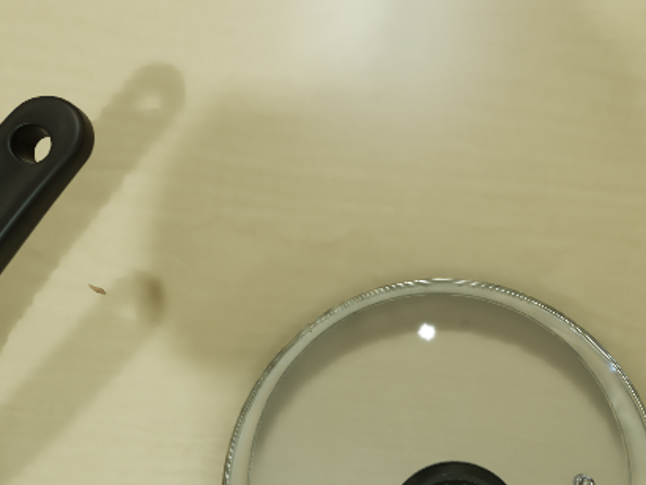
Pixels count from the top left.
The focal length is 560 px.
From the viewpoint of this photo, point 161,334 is 31 cm away.
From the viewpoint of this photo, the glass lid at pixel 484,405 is 23 cm away.
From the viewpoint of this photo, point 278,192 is 31 cm away.
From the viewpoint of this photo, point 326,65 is 32 cm away.
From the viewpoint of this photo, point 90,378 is 31 cm away.
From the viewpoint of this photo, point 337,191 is 31 cm away.
